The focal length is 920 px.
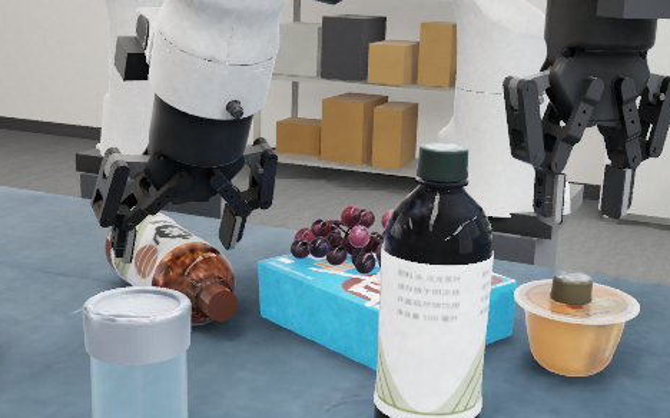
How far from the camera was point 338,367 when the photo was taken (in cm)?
68.2

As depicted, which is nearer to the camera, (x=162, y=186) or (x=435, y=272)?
(x=435, y=272)

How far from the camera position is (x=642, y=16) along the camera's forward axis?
1.777ft

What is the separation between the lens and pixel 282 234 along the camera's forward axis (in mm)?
1025

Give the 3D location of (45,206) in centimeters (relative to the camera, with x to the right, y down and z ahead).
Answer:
(-34.1, -0.2, 110.6)

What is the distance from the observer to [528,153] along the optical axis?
0.614m

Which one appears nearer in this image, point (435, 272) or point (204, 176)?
point (435, 272)

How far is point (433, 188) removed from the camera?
1.759ft

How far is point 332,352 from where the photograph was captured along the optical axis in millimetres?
707

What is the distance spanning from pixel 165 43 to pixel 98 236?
0.398 metres

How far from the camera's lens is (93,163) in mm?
1294

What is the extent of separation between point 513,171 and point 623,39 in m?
0.471

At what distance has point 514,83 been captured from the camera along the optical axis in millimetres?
608

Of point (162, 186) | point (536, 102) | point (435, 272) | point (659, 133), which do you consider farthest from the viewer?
point (162, 186)

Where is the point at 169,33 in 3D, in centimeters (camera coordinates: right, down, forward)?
(-11.3, -12.0, 64.0)

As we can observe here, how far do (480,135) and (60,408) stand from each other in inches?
23.90

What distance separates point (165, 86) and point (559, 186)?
285 mm
